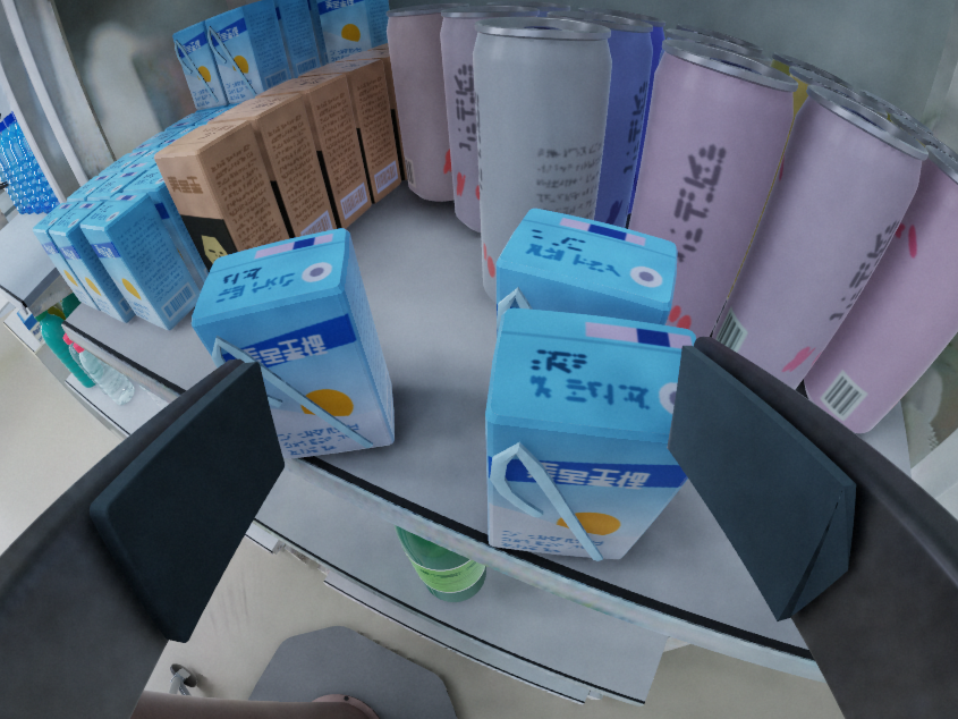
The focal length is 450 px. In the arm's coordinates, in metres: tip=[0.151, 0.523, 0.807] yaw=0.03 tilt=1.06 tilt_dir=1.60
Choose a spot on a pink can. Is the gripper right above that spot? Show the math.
Pink can: pixel (847, 169)
Spot straight below the gripper: (488, 666)
Error right in the picture ~ 0.128 m
Error up in the picture ~ 0.074 m
Picture right, in the arm's axes = (cos(yaw), sin(yaw)) = (cos(0.03), sin(0.03)) = (1.000, 0.030)
Picture up, in the arm's axes = (-sin(yaw), cos(yaw)) = (-0.030, 1.000)
Move = error right * picture right + error up * picture up = 0.128 * (1.000, 0.030) + 0.074 * (-0.030, 1.000) = (0.126, 0.078) m
New position = tip + move = (0.151, 0.523) + (0.126, 0.078) = (0.277, 0.601) m
Length of the move = sqrt(0.126**2 + 0.078**2) = 0.148 m
Lined up (within 0.02 m)? 0.148 >= 0.02, so no
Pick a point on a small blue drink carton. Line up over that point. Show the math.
Small blue drink carton: pixel (303, 337)
Spot straight below the gripper: (488, 666)
Error right in the picture ~ -0.050 m
Error up in the picture ~ 0.052 m
Picture right, in the arm's axes = (cos(yaw), sin(yaw)) = (cos(0.03), sin(0.03)) = (1.000, 0.030)
Picture up, in the arm's axes = (-sin(yaw), cos(yaw)) = (-0.030, 1.000)
Move = error right * picture right + error up * picture up = -0.050 * (1.000, 0.030) + 0.052 * (-0.030, 1.000) = (-0.052, 0.050) m
New position = tip + move = (0.151, 0.523) + (-0.052, 0.050) = (0.099, 0.573) m
Length of the move = sqrt((-0.052)**2 + 0.050**2) = 0.072 m
Lined up before moving (within 0.02 m)? 0.072 >= 0.02, so no
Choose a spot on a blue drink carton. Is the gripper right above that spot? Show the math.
Blue drink carton: pixel (159, 268)
Spot straight below the gripper: (488, 666)
Error right in the picture ~ -0.185 m
Error up in the picture ~ 0.161 m
Picture right, in the arm's axes = (cos(yaw), sin(yaw)) = (cos(0.03), sin(0.03)) = (1.000, 0.030)
Picture up, in the arm's axes = (-sin(yaw), cos(yaw)) = (-0.030, 1.000)
Move = error right * picture right + error up * picture up = -0.185 * (1.000, 0.030) + 0.161 * (-0.030, 1.000) = (-0.190, 0.155) m
New position = tip + move = (0.151, 0.523) + (-0.190, 0.155) = (-0.039, 0.678) m
Length of the move = sqrt((-0.190)**2 + 0.155**2) = 0.245 m
Lined up (within 0.02 m)? 0.245 >= 0.02, so no
